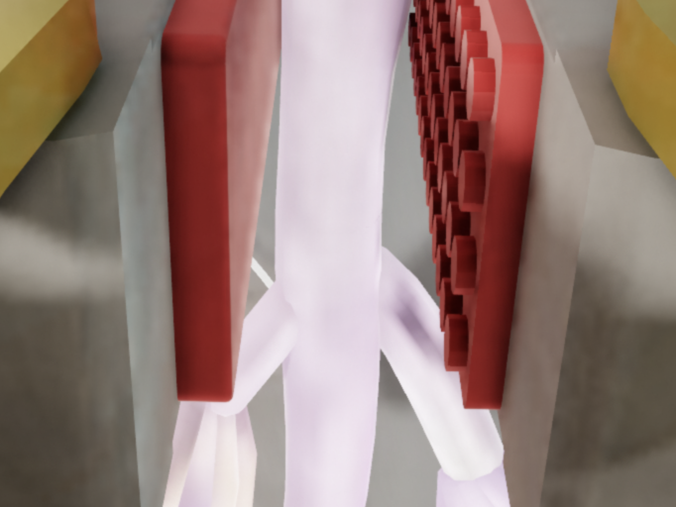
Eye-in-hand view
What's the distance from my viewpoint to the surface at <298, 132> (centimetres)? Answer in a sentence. Along the camera's viewing axis, the surface at <298, 132> is 11.1 cm out.
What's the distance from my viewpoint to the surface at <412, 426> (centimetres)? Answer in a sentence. Along the camera's viewing axis, the surface at <412, 426> is 21.8 cm out.
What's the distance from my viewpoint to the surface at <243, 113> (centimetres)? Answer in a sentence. Along the camera's viewing axis, the surface at <243, 113> is 6.8 cm out.
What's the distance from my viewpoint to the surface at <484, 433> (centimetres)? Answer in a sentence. Along the camera's viewing axis, the surface at <484, 433> is 13.2 cm out.
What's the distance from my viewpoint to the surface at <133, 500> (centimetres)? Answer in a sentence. Along the camera's viewing axis, the surface at <133, 500> is 5.3 cm out.
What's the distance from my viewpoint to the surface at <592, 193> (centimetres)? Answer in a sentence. Along the camera's viewing axis, the surface at <592, 193> is 4.5 cm out.
